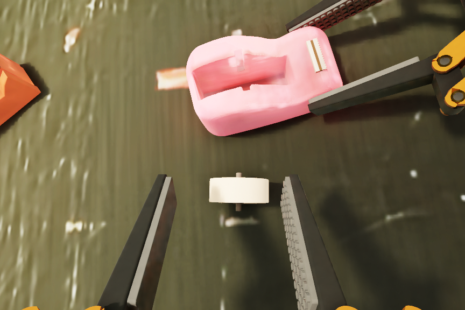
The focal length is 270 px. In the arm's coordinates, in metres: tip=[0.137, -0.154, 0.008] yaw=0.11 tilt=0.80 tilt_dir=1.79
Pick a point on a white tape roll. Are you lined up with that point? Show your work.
White tape roll: pixel (244, 192)
Going straight down, the gripper lands at: (232, 185)
Offset right in the picture ~ 0.007 m
Offset up in the picture ~ -0.005 m
Picture right, in the arm's axes = (cos(yaw), sin(yaw)) = (cos(0.11), sin(0.11)) = (0.994, 0.110)
Picture up, in the arm's axes = (-sin(yaw), cos(yaw)) = (-0.110, 0.994)
Move = offset right * picture right + offset up * picture up = 0.007 * (0.994, 0.110) + (-0.005) * (-0.110, 0.994) = (0.008, -0.004) m
Target = tip + move = (0.137, -0.154) + (0.008, -0.004) = (0.145, -0.158) m
Length of the move = sqrt(0.008**2 + (-0.004)**2) = 0.009 m
Lined up (within 0.02 m)? 0.009 < 0.02, so yes
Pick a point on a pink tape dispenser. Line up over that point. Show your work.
Pink tape dispenser: pixel (240, 69)
Going straight down, the gripper lands at: (232, 185)
Offset right in the picture ~ 0.004 m
Offset up in the picture ~ 0.081 m
Picture right, in the arm's axes = (cos(yaw), sin(yaw)) = (cos(0.11), sin(0.11)) = (0.994, 0.110)
Picture up, in the arm's axes = (-sin(yaw), cos(yaw)) = (-0.110, 0.994)
Move = offset right * picture right + offset up * picture up = 0.004 * (0.994, 0.110) + 0.081 * (-0.110, 0.994) = (-0.005, 0.081) m
Target = tip + move = (0.137, -0.154) + (-0.005, 0.081) = (0.132, -0.073) m
Length of the move = sqrt((-0.005)**2 + 0.081**2) = 0.081 m
Lined up to begin with (within 0.02 m)? 0.081 >= 0.02, so no
